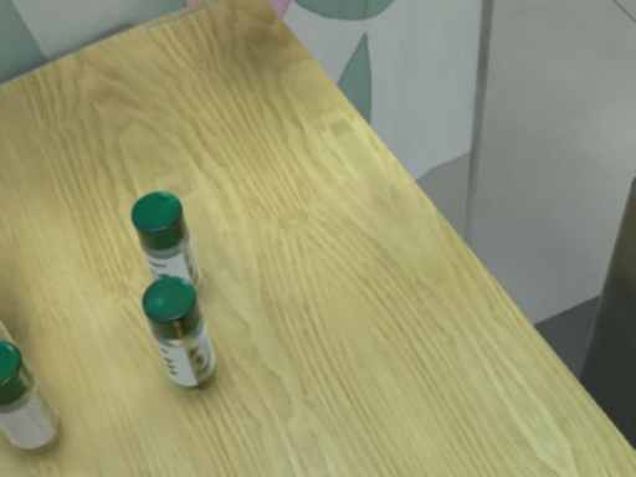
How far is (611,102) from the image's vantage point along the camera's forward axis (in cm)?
184.7

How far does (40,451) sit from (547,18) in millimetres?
1563

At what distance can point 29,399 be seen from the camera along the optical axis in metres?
0.641

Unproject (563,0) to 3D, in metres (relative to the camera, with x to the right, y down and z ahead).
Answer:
(0.488, -0.473, 2.018)

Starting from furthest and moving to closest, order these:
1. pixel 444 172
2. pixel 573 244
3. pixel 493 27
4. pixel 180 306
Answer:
pixel 493 27 → pixel 444 172 → pixel 573 244 → pixel 180 306

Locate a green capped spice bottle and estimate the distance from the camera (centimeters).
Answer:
[25, 431], 66.2 centimeters

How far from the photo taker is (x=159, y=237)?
26.89 inches

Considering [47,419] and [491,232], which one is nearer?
[47,419]

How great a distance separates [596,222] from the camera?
1.689 meters

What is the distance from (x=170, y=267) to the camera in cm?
71.2

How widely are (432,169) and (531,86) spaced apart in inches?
10.73

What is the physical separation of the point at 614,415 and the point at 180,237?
37.0 centimetres

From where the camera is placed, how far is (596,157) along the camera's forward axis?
1773 mm

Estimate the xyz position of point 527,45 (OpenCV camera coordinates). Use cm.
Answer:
(40.2, -37.1, 195.0)

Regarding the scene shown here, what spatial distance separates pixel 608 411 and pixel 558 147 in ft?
3.441

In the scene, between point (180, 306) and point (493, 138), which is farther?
point (493, 138)

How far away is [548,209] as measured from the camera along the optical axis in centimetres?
171.3

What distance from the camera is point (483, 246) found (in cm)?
167.7
